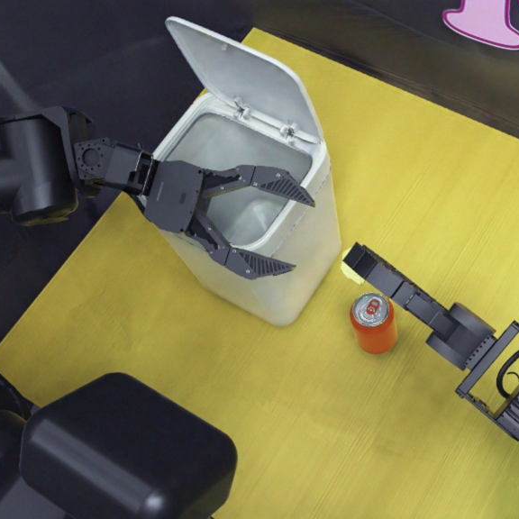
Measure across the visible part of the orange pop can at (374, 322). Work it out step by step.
Physical span: about 6.4 cm
Opposite edges: (353, 328), (395, 318)
Apparent span = sqrt((395 - 353)^2 + (328 - 318)^2) = 43 px
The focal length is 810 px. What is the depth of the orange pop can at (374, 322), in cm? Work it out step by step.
Distance = focal length * physical span / apparent span = 810 * 6.4 / 43 = 120.6 cm
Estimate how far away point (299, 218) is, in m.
1.11
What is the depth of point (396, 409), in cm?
123.6
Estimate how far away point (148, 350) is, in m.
1.31
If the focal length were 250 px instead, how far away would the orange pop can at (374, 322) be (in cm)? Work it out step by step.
Distance = focal length * physical span / apparent span = 250 * 6.4 / 43 = 37.2 cm
